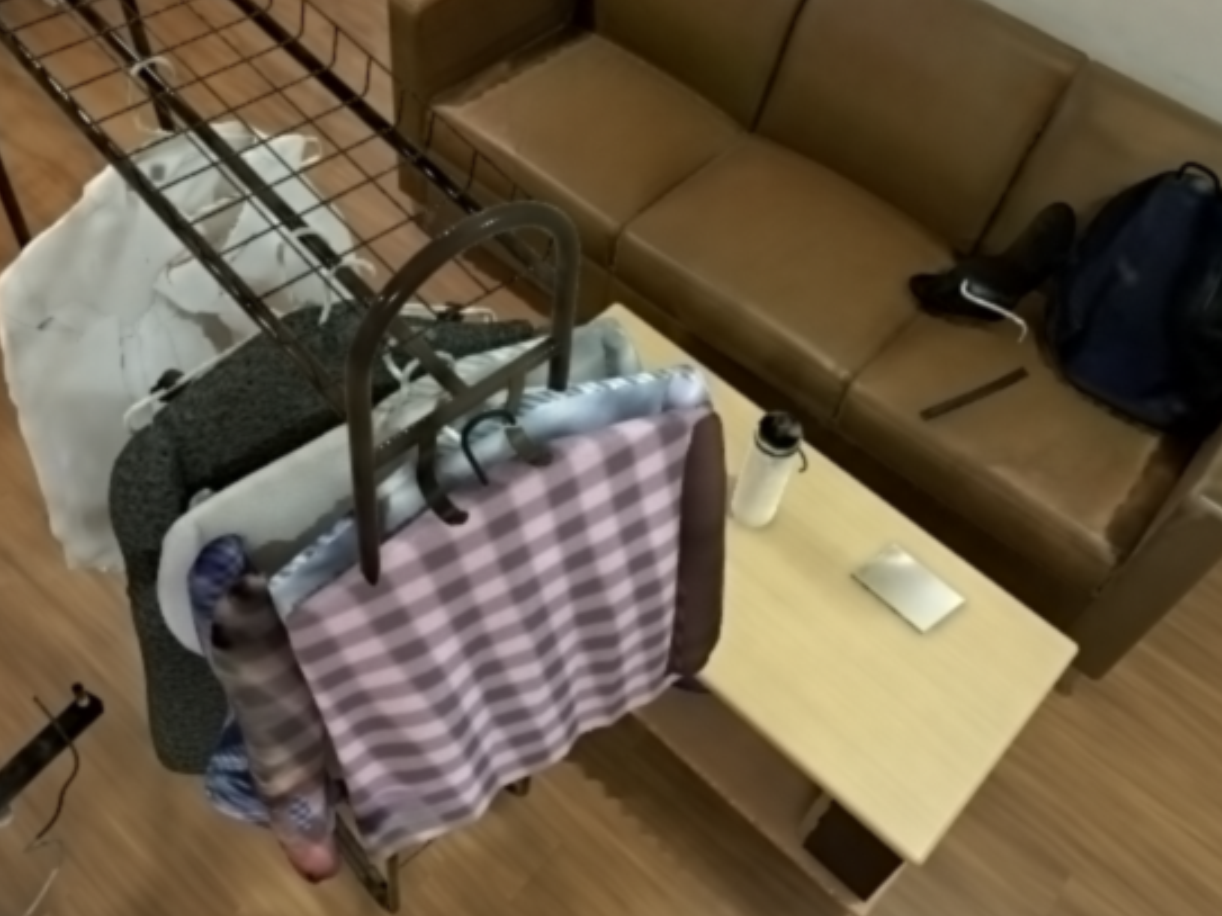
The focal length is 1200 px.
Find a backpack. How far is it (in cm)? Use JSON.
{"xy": [1175, 266], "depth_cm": 216.0}
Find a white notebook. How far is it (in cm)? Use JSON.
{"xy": [896, 566], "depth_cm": 207.1}
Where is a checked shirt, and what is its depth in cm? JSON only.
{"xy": [480, 676], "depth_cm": 135.3}
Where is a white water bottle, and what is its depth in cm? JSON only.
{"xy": [773, 439], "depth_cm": 192.2}
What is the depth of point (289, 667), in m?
1.196
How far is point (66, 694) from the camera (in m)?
2.304
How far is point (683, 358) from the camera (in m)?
2.334
